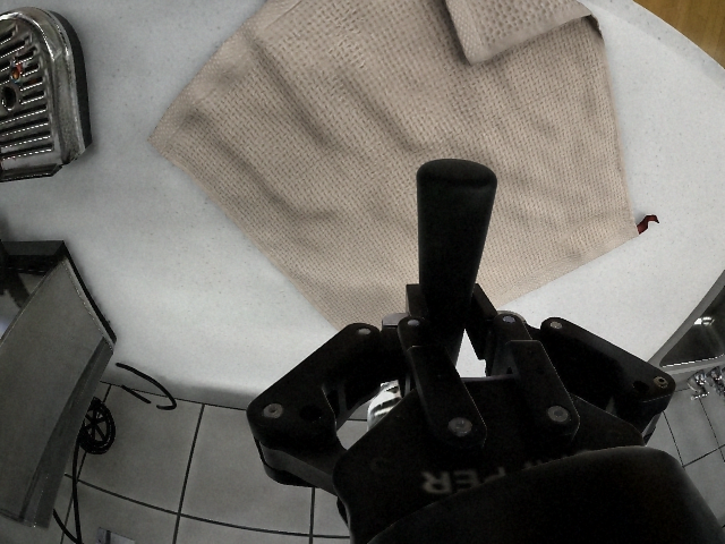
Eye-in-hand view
Prompt: When you look at this photo, can you tell me which of the two, the drip tray grid at (39, 158) or the black round coil at (82, 439), is positioned farther away from the camera that took it?
Response: The black round coil

Prompt: When you look at this photo, can you tell me which of the two, point (141, 77) or point (73, 523), is positioned farther away from the camera that took it?
Response: Point (73, 523)

Prompt: When you look at this photo, can you tell me which of the two, point (586, 47) or point (58, 193), is positioned farther away from the camera that took it?
Response: Point (58, 193)

Prompt: When you look at this photo, can you tell me which of the two, point (212, 56) or point (296, 235), is positioned farther away from the camera that took it?
Response: Point (296, 235)

Prompt: Now find how far the black round coil at (82, 439) is from the drip tray grid at (39, 158).
Response: 16.8 in

Prompt: What's the distance to point (606, 47) from the camera position?
Response: 7.0 in

